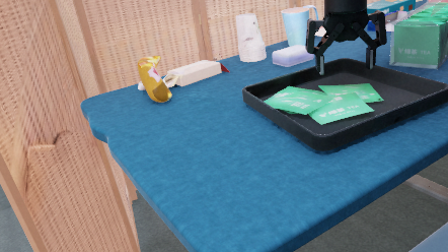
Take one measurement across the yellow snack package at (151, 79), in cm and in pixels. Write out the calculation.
Physical size ~ 4.8 cm
Edge pixels: (141, 83), (161, 77)
Size in the image = sqrt((161 - 141)**2 + (83 - 77)**2) = 21 px
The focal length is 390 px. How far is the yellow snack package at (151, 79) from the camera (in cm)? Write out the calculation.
Depth = focal length * physical size / size in the image = 390 * 4.8 / 21 = 89.1 cm
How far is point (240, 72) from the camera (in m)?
0.980
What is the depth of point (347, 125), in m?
0.650
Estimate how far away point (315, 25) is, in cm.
71.1
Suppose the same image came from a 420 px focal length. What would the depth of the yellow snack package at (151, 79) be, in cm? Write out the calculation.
Depth = focal length * physical size / size in the image = 420 * 4.8 / 21 = 96.0 cm
